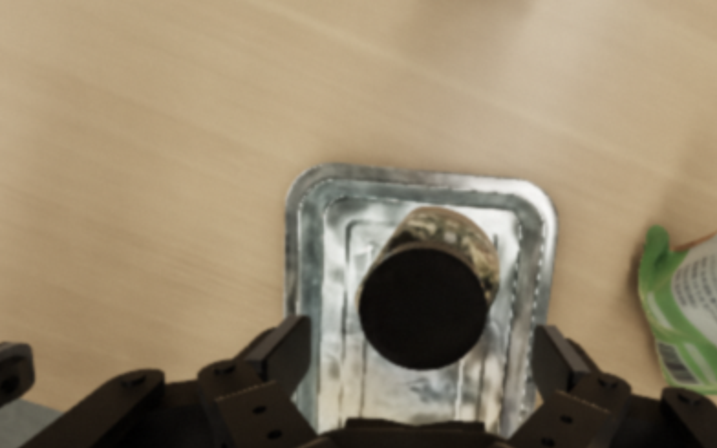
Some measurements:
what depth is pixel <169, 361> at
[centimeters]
33.1 cm
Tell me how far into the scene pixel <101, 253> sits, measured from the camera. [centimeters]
33.0 cm
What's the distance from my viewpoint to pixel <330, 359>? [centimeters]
29.8 cm
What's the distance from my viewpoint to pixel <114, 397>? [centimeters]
9.9 cm
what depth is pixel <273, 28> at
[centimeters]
27.7 cm
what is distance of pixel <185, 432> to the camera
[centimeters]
10.3 cm
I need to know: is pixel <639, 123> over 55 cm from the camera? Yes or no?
no
